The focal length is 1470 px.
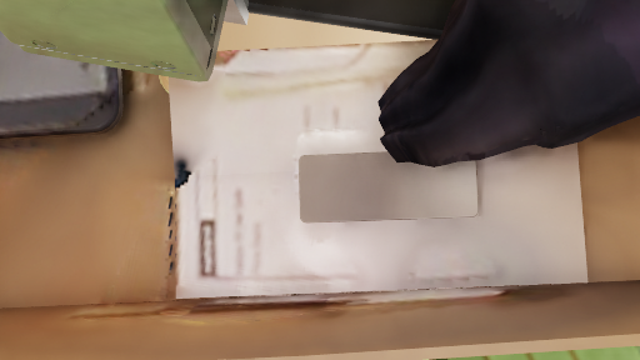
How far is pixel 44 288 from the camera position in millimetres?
453

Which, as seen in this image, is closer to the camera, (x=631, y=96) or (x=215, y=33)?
(x=215, y=33)

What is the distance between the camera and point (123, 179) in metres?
0.457

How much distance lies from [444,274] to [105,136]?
11.5cm

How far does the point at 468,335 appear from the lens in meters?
0.385

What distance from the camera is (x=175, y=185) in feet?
1.485

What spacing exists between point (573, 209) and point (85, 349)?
14.8 cm

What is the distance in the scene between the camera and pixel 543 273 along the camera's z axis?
17.10 inches

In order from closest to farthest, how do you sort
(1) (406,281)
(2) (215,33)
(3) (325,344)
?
(2) (215,33) < (3) (325,344) < (1) (406,281)

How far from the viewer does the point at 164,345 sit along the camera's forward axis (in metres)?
0.401

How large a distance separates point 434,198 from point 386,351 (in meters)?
0.074

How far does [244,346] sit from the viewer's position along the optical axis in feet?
1.294

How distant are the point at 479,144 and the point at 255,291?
8.2cm

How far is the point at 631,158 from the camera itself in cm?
44.0

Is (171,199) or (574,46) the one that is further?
(171,199)

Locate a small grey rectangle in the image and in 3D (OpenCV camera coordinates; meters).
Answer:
(324, 190), at (0.001, 0.003, 0.444)

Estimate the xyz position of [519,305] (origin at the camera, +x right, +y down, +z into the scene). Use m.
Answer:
(0.055, 0.035, 0.408)

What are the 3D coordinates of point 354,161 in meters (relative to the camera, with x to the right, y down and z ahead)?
(0.010, -0.005, 0.444)
